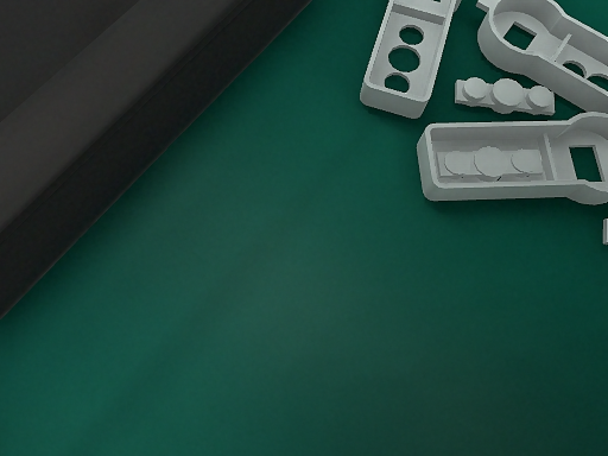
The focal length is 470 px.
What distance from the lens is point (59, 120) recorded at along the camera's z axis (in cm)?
9.7

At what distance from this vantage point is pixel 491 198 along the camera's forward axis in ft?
0.385

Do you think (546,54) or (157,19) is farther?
(546,54)

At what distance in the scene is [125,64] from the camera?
102 millimetres

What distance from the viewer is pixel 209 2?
4.26 inches

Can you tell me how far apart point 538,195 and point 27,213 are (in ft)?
0.374

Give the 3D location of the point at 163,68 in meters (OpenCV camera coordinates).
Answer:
(-0.030, -0.034, 0.102)

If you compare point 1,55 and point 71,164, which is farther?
point 1,55

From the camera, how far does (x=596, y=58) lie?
0.131 meters

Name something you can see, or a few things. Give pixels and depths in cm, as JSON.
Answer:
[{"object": "white cover", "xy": [477, 157], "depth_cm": 11.7}, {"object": "button strip", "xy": [495, 99], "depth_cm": 12.3}]

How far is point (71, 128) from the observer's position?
96mm

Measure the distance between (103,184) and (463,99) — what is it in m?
0.092

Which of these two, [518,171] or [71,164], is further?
[518,171]

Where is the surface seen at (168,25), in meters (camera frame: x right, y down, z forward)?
(-0.030, -0.045, 0.106)

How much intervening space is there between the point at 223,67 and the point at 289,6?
2.7cm

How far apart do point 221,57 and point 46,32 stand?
4.7 cm

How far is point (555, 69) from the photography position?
123 mm

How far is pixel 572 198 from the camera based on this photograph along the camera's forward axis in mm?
118
